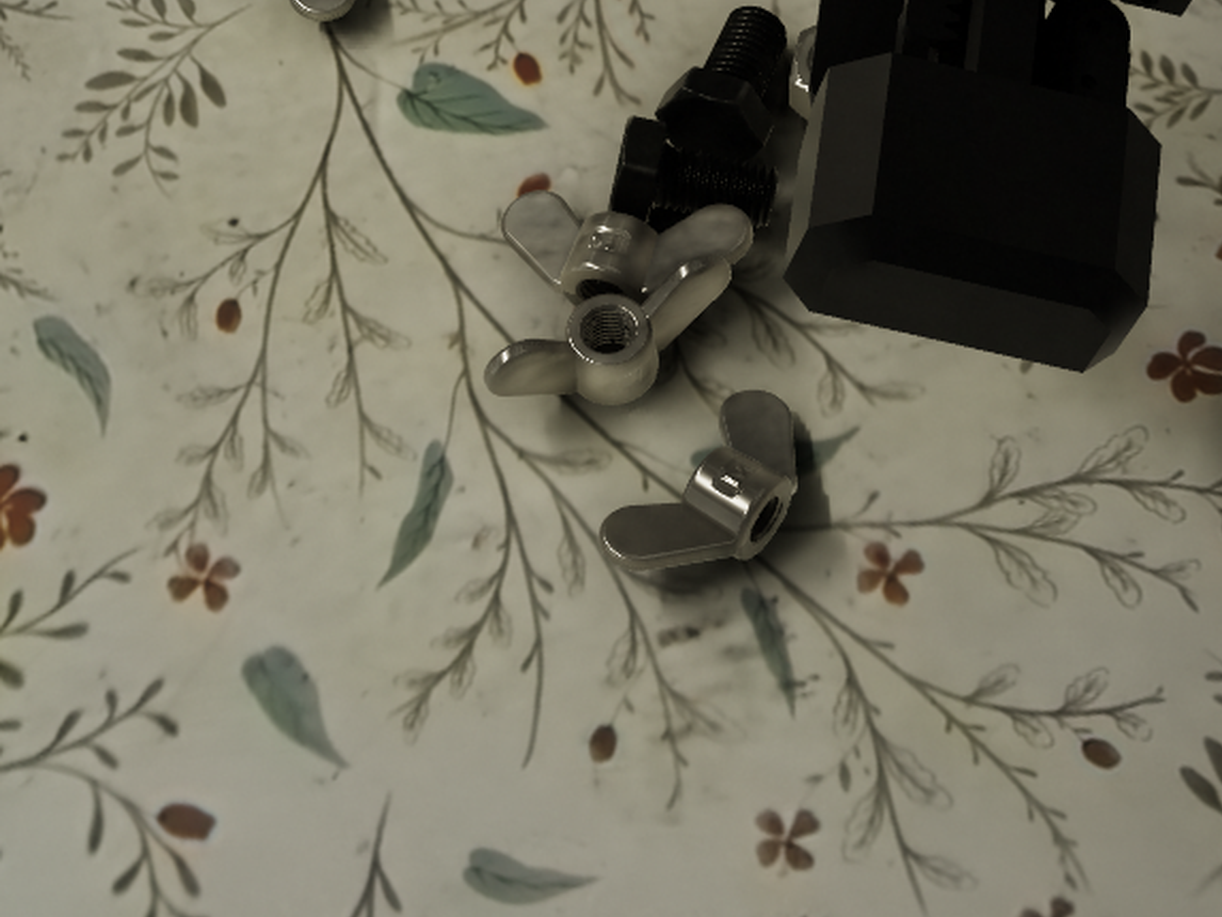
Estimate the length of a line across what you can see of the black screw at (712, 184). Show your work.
True size ≈ 3.4 cm
Endpoints: (618, 163), (773, 198)
Size in the image = √((773 - 618)² + (198 - 163)²) = 159 px
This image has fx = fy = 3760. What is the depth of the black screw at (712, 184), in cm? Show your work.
Depth = focal length × true size / size in the image = 3760 × 3.4 / 159 = 80.4 cm
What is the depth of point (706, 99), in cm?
79.6
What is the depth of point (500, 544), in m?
0.775
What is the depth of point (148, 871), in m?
0.745
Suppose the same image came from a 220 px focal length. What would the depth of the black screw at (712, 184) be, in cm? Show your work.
Depth = focal length × true size / size in the image = 220 × 3.4 / 159 = 4.7 cm
